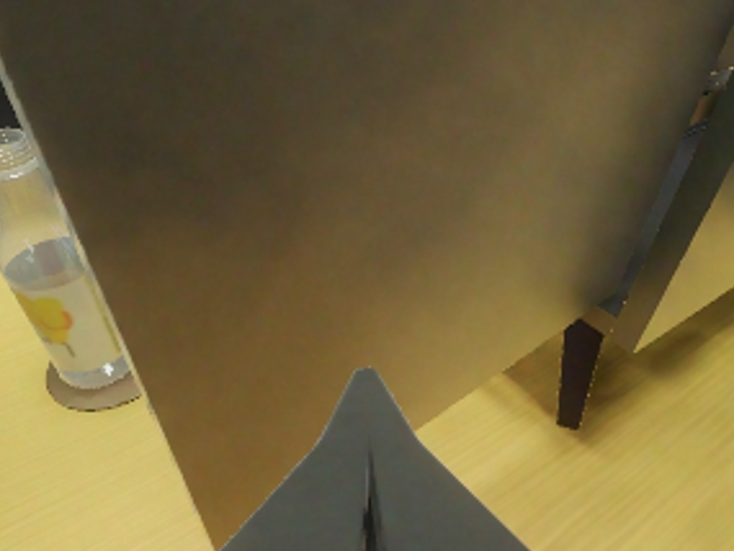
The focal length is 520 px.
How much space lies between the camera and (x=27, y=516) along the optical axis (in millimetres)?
336

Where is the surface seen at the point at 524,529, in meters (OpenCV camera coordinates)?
(0.102, 0.167, 0.336)

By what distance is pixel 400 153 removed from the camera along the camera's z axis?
0.453ft

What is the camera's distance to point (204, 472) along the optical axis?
0.504 feet

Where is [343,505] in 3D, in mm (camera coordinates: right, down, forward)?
(-3, 27, 60)

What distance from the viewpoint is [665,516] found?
346mm

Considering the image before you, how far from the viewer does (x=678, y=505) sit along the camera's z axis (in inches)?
13.84

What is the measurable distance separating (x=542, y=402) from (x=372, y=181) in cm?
33.8

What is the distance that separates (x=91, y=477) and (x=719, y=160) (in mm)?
417

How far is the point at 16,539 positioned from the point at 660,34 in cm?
43.9

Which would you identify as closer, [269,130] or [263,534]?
[263,534]

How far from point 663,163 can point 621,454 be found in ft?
0.747

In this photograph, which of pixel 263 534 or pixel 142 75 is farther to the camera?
pixel 142 75

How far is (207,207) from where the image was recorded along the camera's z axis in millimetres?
109

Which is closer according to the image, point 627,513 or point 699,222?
point 699,222

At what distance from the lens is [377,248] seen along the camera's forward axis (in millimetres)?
152

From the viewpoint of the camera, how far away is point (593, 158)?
0.209 meters

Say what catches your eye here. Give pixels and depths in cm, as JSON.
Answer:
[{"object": "coaster", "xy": [124, 392], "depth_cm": 41.4}]
